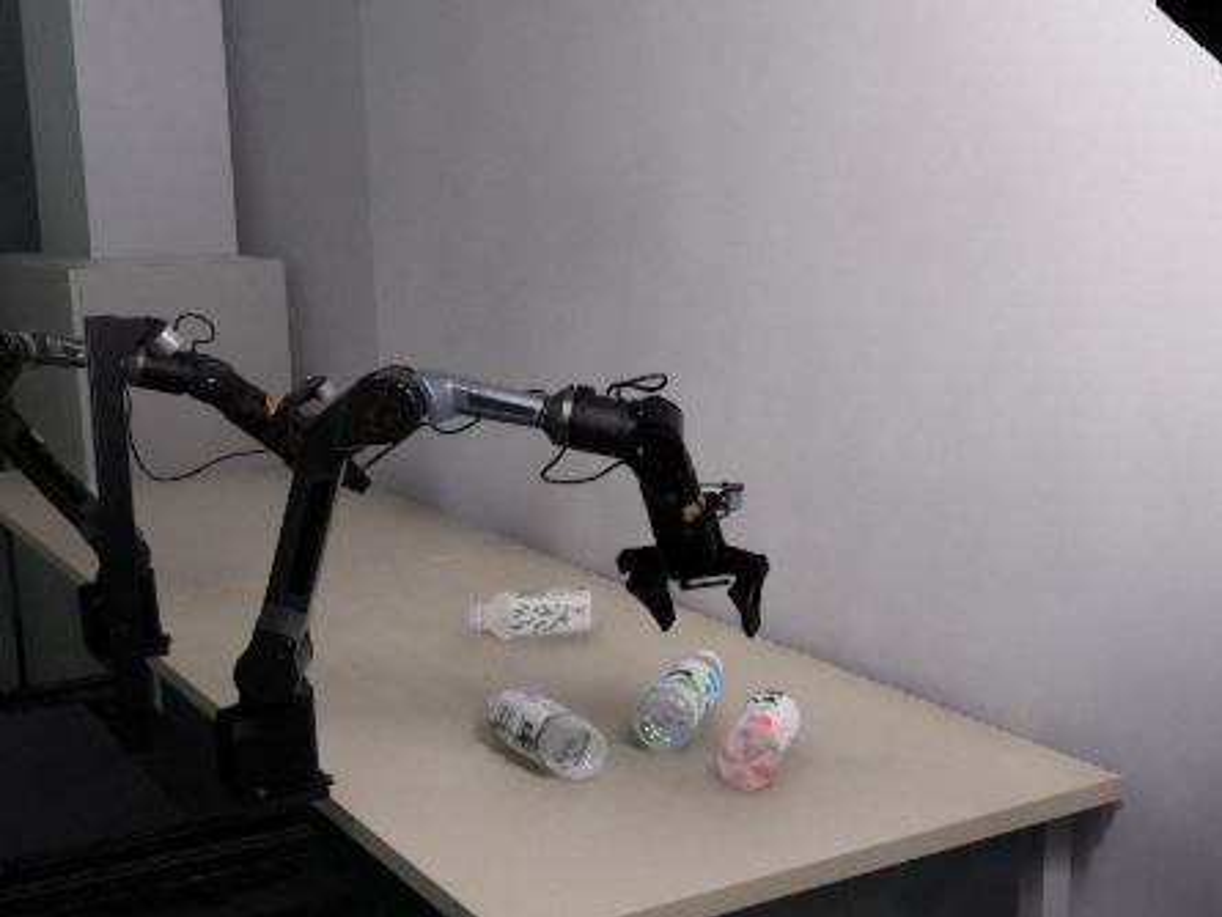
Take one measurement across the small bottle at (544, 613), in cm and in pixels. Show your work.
Real size ~ 16.6 cm
Endpoints: (478, 617), (601, 610)
Size in the image = sqrt((601 - 478)**2 + (617 - 610)**2) = 123 px
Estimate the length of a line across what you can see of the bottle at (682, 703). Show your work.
Real size ~ 5.7 cm
Endpoints: (660, 683), (699, 719)
Size in the image = sqrt((699 - 660)**2 + (719 - 683)**2) = 53 px
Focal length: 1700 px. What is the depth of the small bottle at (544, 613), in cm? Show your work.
Depth = focal length * real size / size in the image = 1700 * 16.6 / 123 = 229.4 cm
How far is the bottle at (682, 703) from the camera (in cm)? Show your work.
Depth = focal length * real size / size in the image = 1700 * 5.7 / 53 = 182.8 cm
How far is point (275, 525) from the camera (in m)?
3.085
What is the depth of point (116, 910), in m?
1.615
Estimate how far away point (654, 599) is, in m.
1.746
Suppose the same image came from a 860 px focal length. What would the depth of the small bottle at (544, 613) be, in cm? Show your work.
Depth = focal length * real size / size in the image = 860 * 16.6 / 123 = 116.1 cm
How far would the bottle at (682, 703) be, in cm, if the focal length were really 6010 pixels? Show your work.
Depth = focal length * real size / size in the image = 6010 * 5.7 / 53 = 646.4 cm
